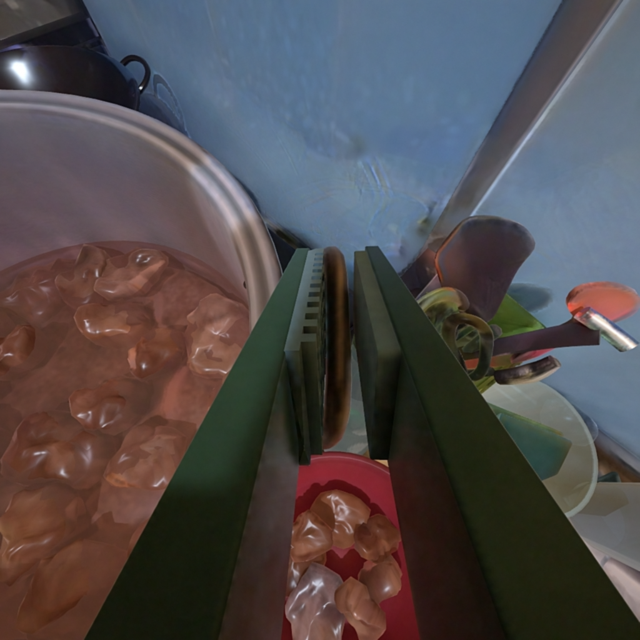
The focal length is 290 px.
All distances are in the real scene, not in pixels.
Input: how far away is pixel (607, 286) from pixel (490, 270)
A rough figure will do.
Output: 0.07 m
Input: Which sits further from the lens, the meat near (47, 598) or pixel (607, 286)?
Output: pixel (607, 286)
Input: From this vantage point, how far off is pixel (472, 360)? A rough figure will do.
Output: 0.30 m.
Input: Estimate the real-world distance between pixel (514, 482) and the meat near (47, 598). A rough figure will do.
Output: I'd say 0.24 m.
